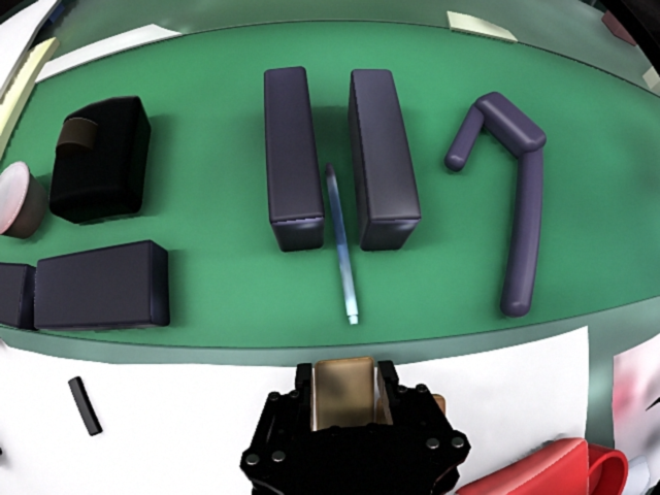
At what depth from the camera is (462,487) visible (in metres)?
0.187

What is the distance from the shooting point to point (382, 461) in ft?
0.328

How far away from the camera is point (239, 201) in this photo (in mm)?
257

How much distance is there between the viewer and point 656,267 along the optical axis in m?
0.249

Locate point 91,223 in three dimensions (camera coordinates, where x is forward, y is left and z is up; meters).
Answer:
(0.249, 0.230, 0.023)

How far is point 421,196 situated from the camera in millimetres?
262

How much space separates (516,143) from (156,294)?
0.333 m

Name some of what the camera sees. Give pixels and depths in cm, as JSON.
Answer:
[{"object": "pen", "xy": [344, 275], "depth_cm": 23.2}, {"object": "black tape dispenser", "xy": [117, 174], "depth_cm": 21.1}]

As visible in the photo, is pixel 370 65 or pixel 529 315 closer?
pixel 529 315

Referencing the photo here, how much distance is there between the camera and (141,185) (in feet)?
0.803

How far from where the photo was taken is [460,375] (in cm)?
21.5

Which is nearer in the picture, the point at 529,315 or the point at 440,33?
the point at 529,315

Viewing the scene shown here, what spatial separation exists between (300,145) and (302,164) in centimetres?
1.5

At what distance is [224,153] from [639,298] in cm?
47.0

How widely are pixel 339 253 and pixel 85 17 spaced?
0.654m

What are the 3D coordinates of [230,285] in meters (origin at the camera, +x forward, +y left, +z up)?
(0.237, 0.076, -0.029)

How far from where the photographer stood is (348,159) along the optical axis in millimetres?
270

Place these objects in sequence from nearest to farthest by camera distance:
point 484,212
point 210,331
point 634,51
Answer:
point 210,331 < point 484,212 < point 634,51
